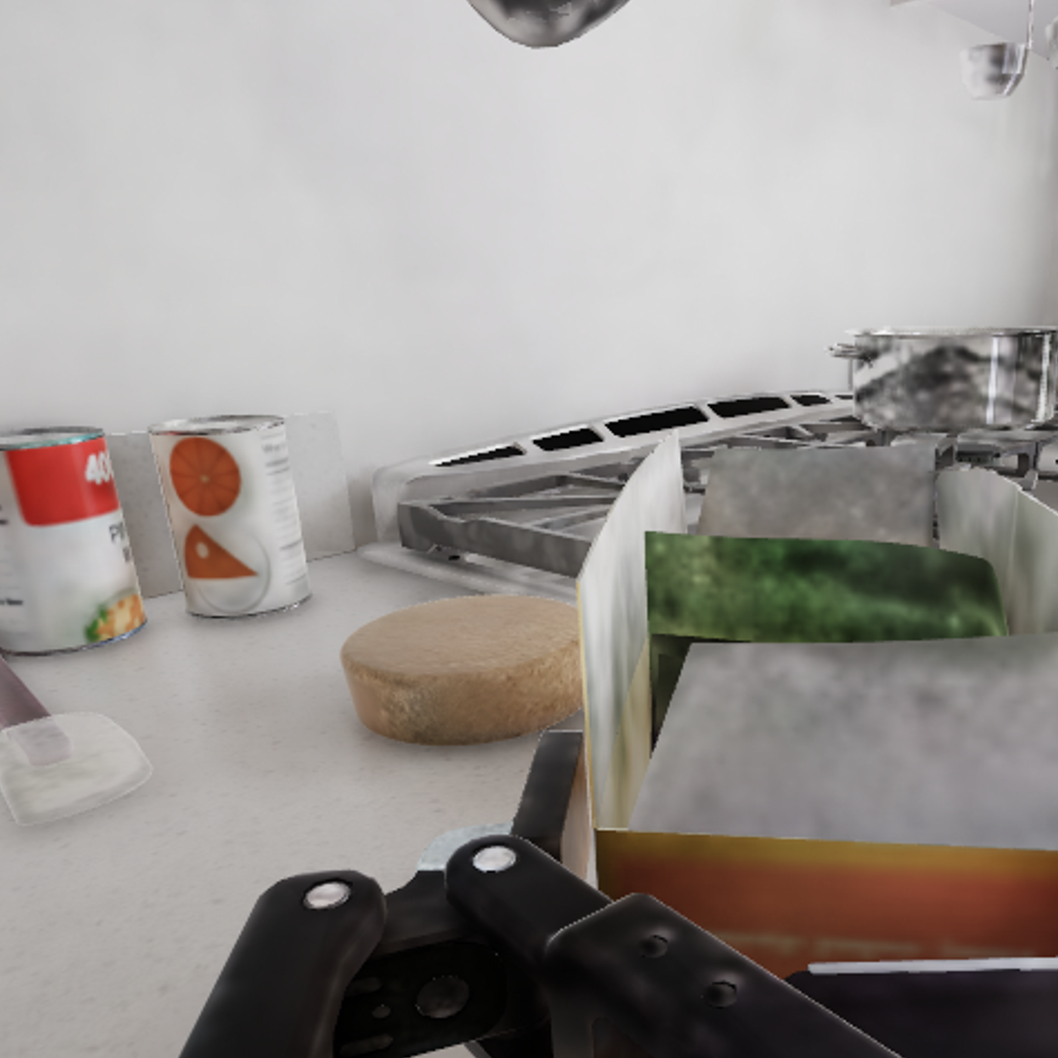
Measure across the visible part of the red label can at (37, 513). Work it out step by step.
True size ≈ 13.2 cm
Edges: (18, 428), (69, 653)
Apparent size = √((69 - 18)² + (653 - 428)²) = 231 px
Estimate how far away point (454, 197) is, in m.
0.715
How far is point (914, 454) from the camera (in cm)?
22.6
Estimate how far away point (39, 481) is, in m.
0.464
